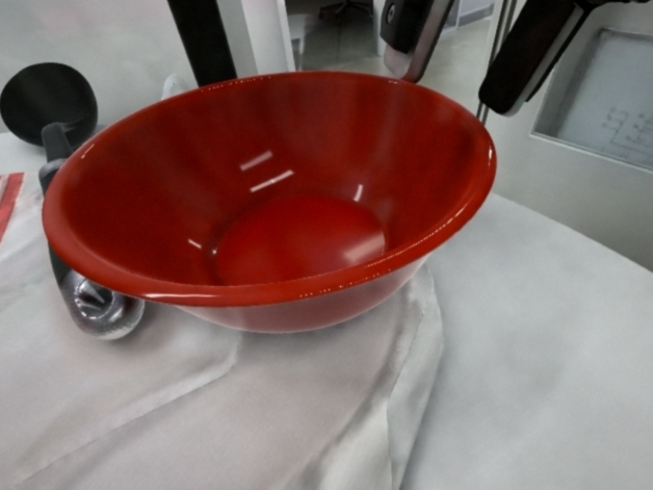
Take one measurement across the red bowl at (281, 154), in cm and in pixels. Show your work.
Physical size ≈ 14.0 cm
Edge pixels: (43, 201), (484, 201)
Size in the image = 484 − 43 = 441 px
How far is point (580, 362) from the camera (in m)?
0.13
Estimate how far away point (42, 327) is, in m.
0.15
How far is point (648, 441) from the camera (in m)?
0.11
